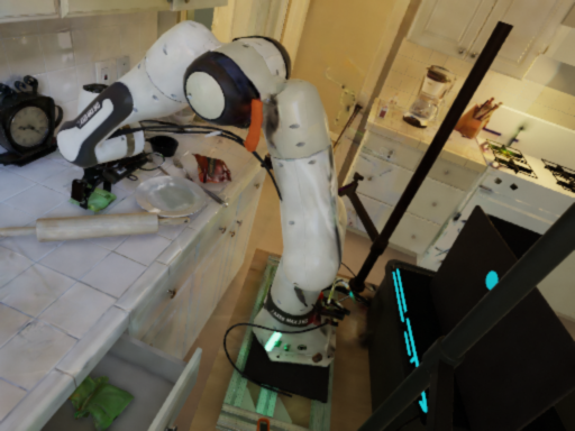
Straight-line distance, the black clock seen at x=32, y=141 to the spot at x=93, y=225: 411 millimeters.
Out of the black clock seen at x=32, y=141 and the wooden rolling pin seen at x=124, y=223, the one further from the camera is the black clock.
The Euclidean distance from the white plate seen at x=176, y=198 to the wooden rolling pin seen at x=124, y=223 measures 224 millimeters.
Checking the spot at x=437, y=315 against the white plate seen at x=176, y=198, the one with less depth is the spot at x=437, y=315.
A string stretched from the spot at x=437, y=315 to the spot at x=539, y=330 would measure 311 millimeters.
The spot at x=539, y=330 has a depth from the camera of 474 millimeters.
